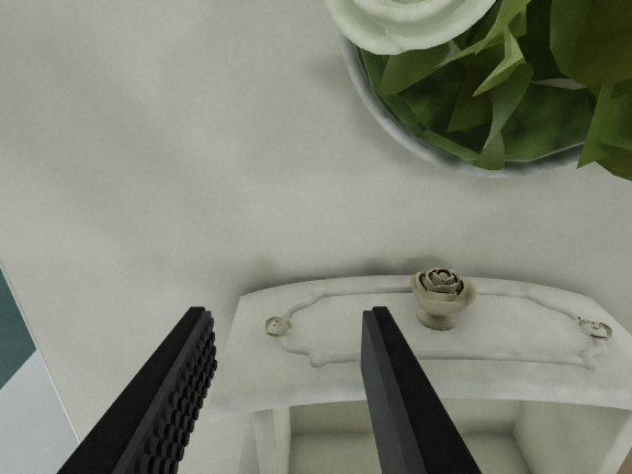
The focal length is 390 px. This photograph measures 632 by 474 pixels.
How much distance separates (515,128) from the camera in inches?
3.66

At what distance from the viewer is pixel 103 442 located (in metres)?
0.066

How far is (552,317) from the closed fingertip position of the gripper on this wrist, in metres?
0.120

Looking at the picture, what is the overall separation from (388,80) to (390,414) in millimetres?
65

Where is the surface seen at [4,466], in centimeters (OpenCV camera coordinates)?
(-30.5, 22.5, 37.3)

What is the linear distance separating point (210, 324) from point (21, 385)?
0.497 m

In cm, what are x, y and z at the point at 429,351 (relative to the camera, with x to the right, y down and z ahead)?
(4.1, 4.2, 14.1)

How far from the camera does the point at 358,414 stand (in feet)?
0.756

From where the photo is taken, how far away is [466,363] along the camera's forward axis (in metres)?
0.139

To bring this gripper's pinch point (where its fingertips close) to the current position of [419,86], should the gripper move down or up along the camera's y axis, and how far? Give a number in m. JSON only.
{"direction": "up", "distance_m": 0.066}

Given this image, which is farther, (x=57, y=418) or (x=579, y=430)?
(x=57, y=418)

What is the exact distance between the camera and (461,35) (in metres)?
0.075

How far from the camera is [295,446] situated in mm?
231

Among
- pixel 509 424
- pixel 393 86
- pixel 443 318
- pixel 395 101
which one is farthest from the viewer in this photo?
pixel 509 424

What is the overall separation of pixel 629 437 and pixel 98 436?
189mm

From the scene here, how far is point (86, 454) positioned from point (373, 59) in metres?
0.099

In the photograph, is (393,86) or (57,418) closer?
(393,86)

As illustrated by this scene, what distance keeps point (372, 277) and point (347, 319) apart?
0.034 m

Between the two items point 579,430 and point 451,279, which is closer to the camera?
point 451,279

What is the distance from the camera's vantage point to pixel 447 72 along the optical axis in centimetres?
8.6

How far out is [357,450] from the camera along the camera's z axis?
22.8 cm

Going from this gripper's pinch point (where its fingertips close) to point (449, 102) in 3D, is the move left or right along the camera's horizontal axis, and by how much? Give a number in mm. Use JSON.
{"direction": "right", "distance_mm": 39}

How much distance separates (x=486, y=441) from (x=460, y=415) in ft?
0.078

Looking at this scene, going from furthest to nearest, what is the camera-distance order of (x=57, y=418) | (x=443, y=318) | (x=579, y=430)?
(x=57, y=418)
(x=579, y=430)
(x=443, y=318)

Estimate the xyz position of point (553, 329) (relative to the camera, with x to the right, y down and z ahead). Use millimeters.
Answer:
(98, 38, 160)

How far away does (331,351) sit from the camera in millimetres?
147

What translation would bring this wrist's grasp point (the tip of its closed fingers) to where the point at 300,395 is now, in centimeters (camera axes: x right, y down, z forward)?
(0.3, 2.4, 1.4)
